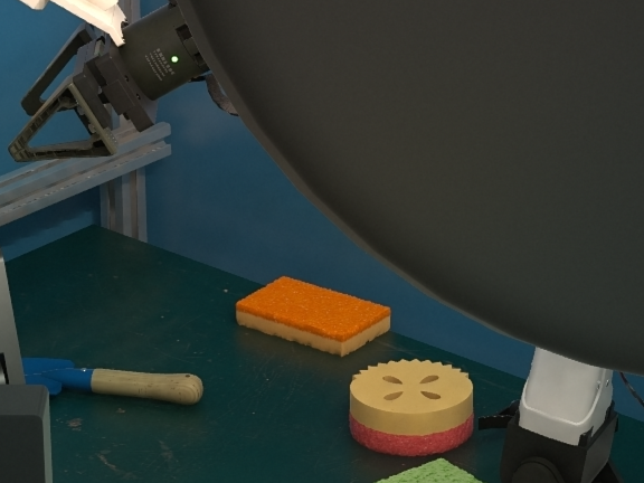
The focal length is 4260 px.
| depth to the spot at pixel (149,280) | 3.7 m |
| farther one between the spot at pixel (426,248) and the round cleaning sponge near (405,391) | The round cleaning sponge near (405,391) |
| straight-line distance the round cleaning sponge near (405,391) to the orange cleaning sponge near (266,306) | 0.2 m |
